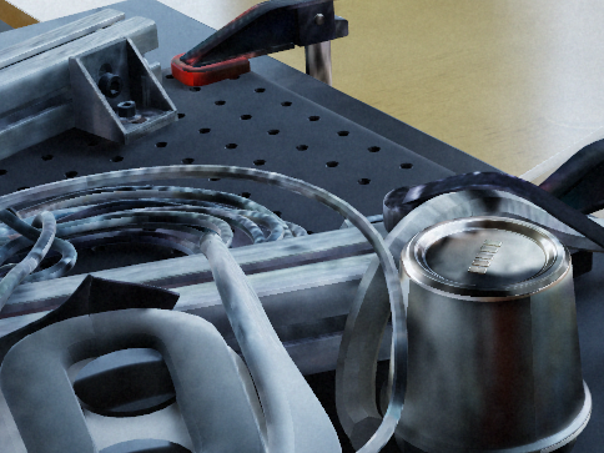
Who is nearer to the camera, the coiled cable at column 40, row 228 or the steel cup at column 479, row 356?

The steel cup.

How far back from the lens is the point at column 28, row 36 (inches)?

37.4 in.

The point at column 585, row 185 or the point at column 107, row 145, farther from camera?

The point at column 107, row 145.

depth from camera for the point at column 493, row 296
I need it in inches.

19.4 in.

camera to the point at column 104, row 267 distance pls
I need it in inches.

25.6 in.

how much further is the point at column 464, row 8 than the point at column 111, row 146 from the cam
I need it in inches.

21.6 in.

